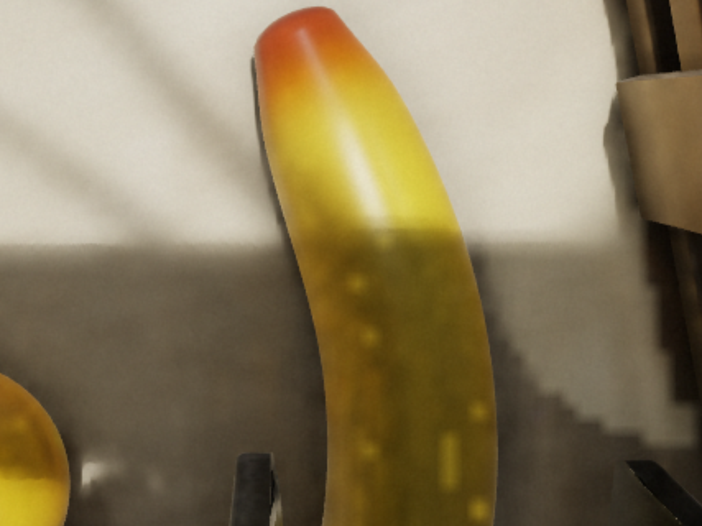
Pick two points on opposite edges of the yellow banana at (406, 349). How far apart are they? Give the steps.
Actual span: about 3.4 cm
Edge pixels: (320, 357), (488, 342)
Span in pixels = sqrt((488 - 320)^2 + (357 - 342)^2) = 169 px
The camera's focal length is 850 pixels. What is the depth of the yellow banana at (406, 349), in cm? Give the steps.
Distance from the camera = focal length * actual span / span in pixels = 850 * 3.4 / 169 = 17.1 cm
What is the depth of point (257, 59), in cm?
17.0
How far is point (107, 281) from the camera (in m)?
0.19
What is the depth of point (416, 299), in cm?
16.1
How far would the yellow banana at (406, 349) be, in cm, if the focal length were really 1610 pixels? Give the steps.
Distance from the camera = focal length * actual span / span in pixels = 1610 * 3.4 / 169 = 32.4 cm
